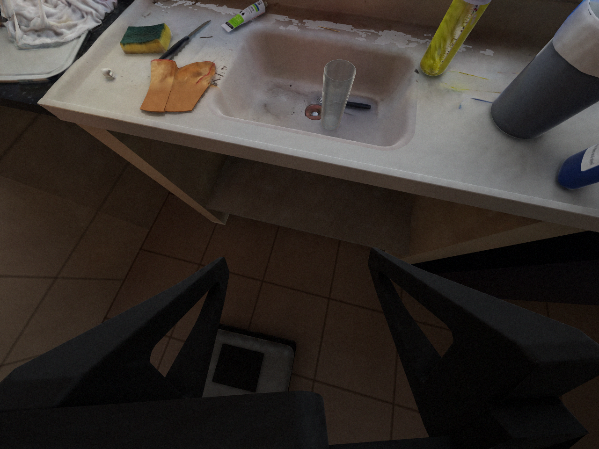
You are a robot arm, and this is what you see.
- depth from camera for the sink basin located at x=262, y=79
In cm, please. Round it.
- ~58 centimeters.
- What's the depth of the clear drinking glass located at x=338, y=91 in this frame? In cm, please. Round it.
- ~41 centimeters.
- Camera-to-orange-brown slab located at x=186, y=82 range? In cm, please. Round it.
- ~43 centimeters.
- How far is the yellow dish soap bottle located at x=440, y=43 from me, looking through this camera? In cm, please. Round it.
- ~39 centimeters.
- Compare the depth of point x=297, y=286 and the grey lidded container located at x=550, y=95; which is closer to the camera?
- The grey lidded container located at x=550, y=95.
